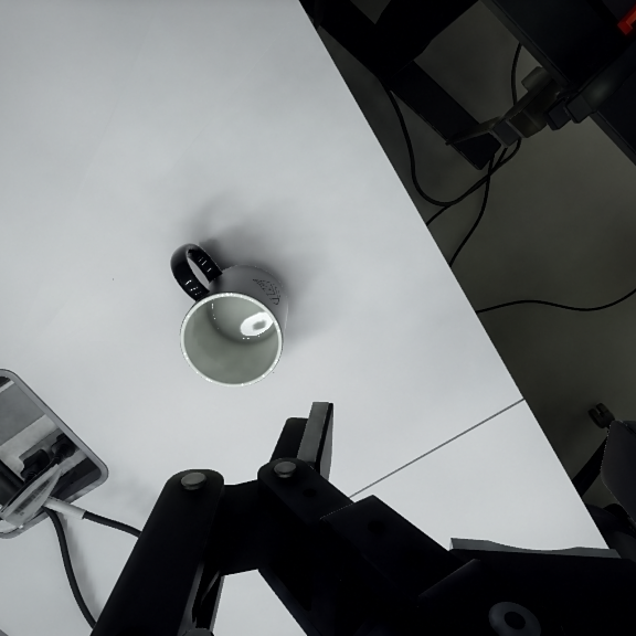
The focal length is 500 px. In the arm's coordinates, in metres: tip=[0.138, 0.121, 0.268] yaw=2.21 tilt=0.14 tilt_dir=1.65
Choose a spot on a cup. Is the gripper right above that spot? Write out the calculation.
Cup: at (230, 325)
Spot straight below the gripper: (363, 240)
Offset right in the picture ~ -0.128 m
Offset up in the picture ~ -0.087 m
Picture right, in the arm's axes = (cos(yaw), sin(yaw)) = (cos(2.21), sin(2.21)) = (-0.597, 0.803)
Picture up, in the arm's axes = (-sin(yaw), cos(yaw)) = (-0.803, -0.597)
Move = offset right * picture right + offset up * picture up = -0.128 * (-0.597, 0.803) + (-0.087) * (-0.803, -0.597) = (0.146, -0.051) m
Goal = tip + move = (0.138, 0.121) + (0.146, -0.051) = (0.284, 0.070) m
Distance to move = sqrt(0.146**2 + (-0.051)**2) = 0.155 m
Lined up (within 0.02 m)? 0.155 >= 0.02, so no
